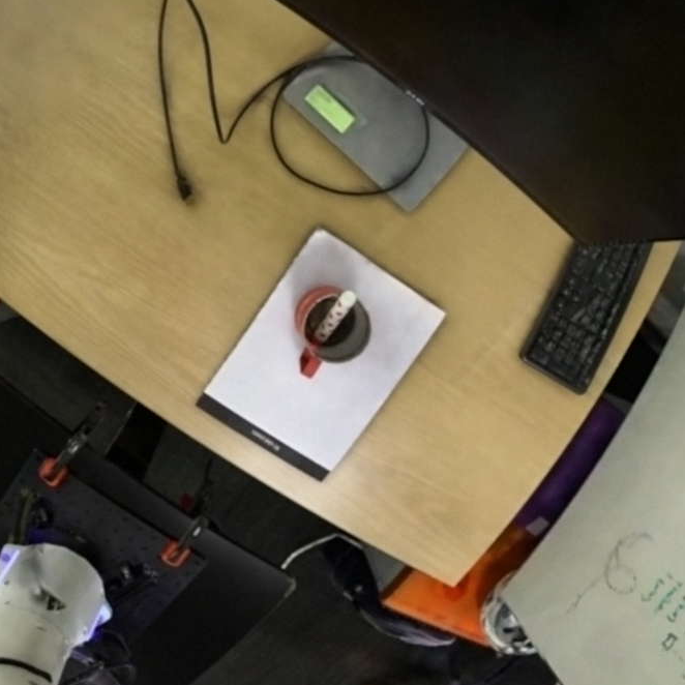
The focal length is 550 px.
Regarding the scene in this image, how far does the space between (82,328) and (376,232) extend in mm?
421

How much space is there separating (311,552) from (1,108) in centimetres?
149.6

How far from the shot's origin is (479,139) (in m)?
0.54

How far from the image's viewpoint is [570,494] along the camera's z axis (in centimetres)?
114.5

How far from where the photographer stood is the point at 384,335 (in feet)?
2.46

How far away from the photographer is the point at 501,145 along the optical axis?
0.52m

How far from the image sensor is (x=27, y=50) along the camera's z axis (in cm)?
59.4

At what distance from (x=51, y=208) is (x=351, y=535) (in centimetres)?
136.2

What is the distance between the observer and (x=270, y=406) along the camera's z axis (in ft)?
2.44

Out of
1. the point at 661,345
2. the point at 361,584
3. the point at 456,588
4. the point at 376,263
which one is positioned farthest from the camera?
the point at 661,345

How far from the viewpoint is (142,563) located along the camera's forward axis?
0.75 meters

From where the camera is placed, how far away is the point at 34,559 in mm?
643

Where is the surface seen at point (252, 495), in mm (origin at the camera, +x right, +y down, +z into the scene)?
(-250, 459, 1590)

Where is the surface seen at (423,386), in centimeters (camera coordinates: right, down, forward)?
(11.7, 6.4, 78.8)

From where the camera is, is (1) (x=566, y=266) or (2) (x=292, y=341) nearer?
(2) (x=292, y=341)

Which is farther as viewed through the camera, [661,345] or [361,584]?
[661,345]

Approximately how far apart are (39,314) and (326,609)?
1.46m
